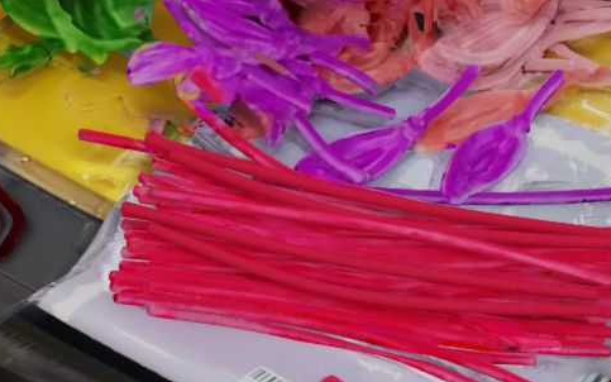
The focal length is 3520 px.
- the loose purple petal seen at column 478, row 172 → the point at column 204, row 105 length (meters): 0.16
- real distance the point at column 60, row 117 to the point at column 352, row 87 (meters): 0.17
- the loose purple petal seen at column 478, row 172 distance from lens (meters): 2.04
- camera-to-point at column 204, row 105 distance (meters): 2.03
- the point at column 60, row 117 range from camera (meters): 2.09
